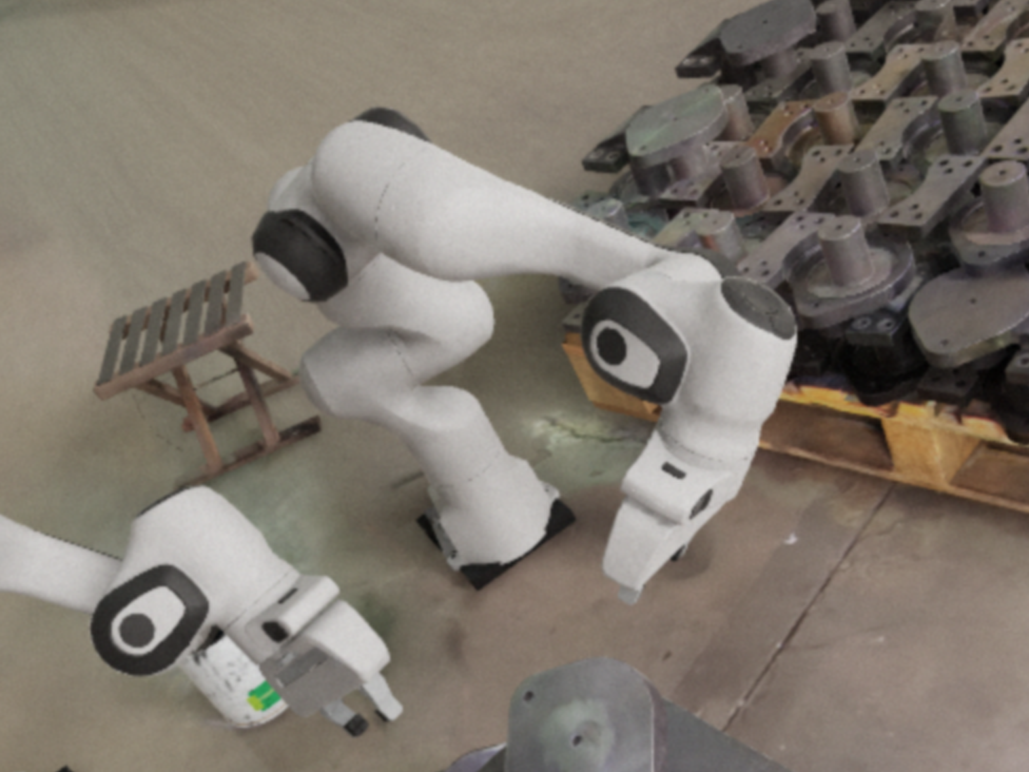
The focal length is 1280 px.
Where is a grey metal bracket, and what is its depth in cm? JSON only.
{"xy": [578, 716], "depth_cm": 96.9}
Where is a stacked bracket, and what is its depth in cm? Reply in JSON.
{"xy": [1017, 203], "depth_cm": 139.8}
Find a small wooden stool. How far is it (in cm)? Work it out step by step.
Location: (165, 325)
Endpoints: (162, 299), (236, 467)
Apparent span = sqrt((236 - 162)**2 + (467 - 299)**2) = 184 px
True span ~ 32.3 cm
Depth = focal length * true span / apparent span = 1280 * 32.3 / 184 = 224.7 cm
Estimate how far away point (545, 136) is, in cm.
281.3
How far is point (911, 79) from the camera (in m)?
1.734
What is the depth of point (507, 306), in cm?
231.6
